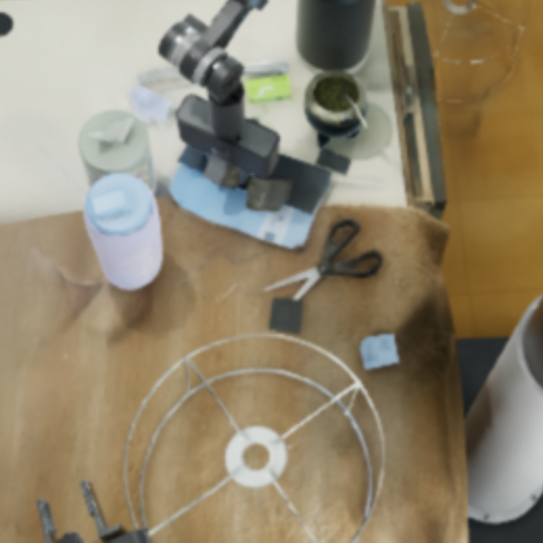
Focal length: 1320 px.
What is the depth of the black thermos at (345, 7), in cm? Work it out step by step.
Real size ≈ 11.6 cm
Opposite edges: (296, 5), (375, 9)
Size in the image = √((375 − 296)² + (9 − 5)²) = 79 px
Distance from the camera = focal length × real size ÷ size in the image = 1320 × 11.6 ÷ 79 = 193.8 cm
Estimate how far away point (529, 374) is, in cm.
179.9
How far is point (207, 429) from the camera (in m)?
1.83
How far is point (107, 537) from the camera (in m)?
1.45
